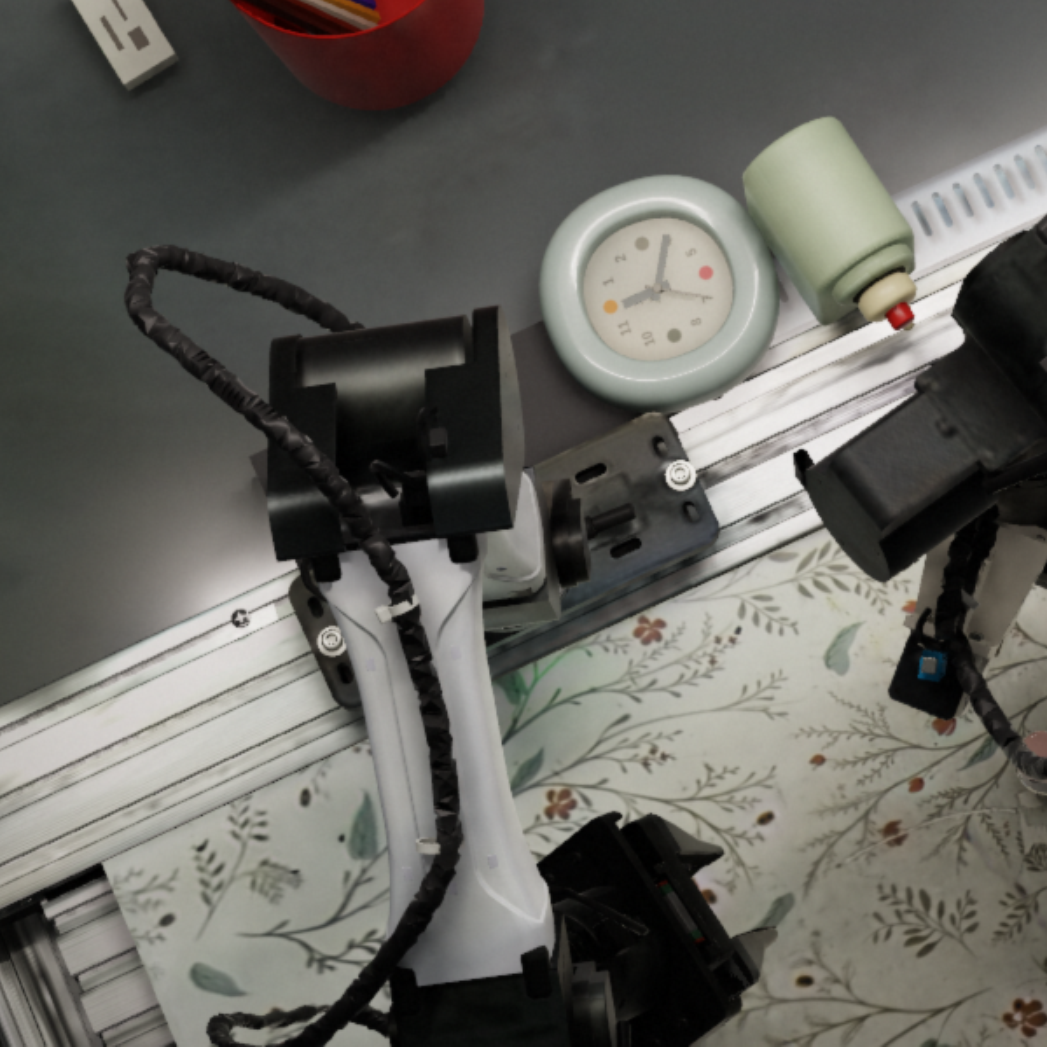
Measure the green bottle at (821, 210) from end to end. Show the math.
Physical span ≈ 10.5 cm
Edges: (776, 141), (901, 330)
Span in pixels = √((901 − 776)² + (330 − 141)²) = 227 px
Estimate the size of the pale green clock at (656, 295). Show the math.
Physical span ≈ 11.3 cm
Edges: (547, 332), (772, 257)
Span in pixels = √((772 − 547)² + (332 − 257)²) = 237 px
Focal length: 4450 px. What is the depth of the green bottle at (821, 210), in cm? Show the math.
Distance = focal length × physical span ÷ span in pixels = 4450 × 10.5 ÷ 227 = 205.8 cm
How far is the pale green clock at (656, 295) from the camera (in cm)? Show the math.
Distance = focal length × physical span ÷ span in pixels = 4450 × 11.3 ÷ 237 = 212.2 cm
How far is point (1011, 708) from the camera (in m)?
2.097
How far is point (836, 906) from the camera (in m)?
2.085
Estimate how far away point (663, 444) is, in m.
2.137
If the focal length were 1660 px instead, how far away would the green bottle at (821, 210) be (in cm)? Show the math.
Distance = focal length × physical span ÷ span in pixels = 1660 × 10.5 ÷ 227 = 76.8 cm
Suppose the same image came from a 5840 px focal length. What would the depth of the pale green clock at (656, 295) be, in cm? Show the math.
Distance = focal length × physical span ÷ span in pixels = 5840 × 11.3 ÷ 237 = 278.4 cm
